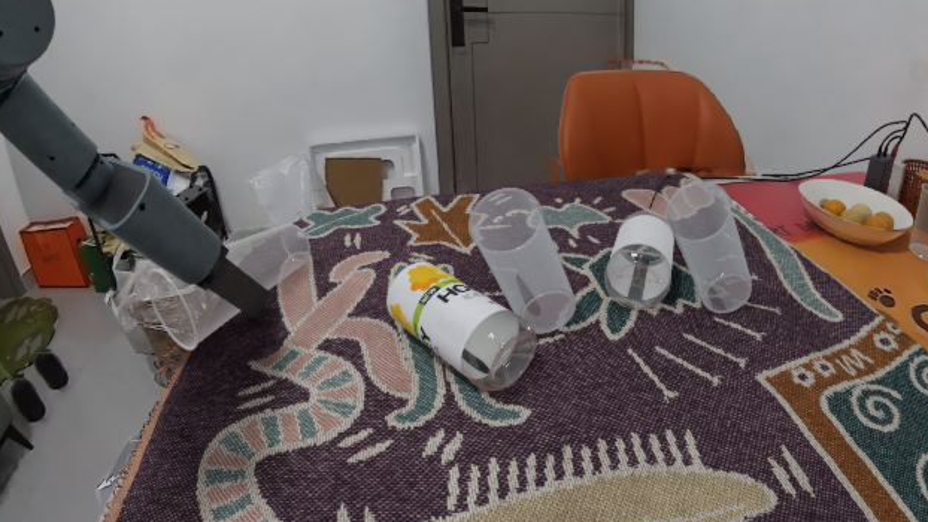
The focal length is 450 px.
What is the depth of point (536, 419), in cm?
28.2
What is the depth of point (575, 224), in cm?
54.6
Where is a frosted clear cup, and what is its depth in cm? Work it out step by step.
Location: (508, 245)
Edge pixels: (493, 276), (554, 245)
Span in pixels = √((554 - 493)² + (276 - 245)²) = 68 px
True span ≈ 6.0 cm
Depth = focal length · true span / span in pixels = 450 · 6.0 / 68 = 39.7 cm
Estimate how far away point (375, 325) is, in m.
0.384
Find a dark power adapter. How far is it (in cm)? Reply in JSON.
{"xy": [879, 184], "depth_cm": 52.2}
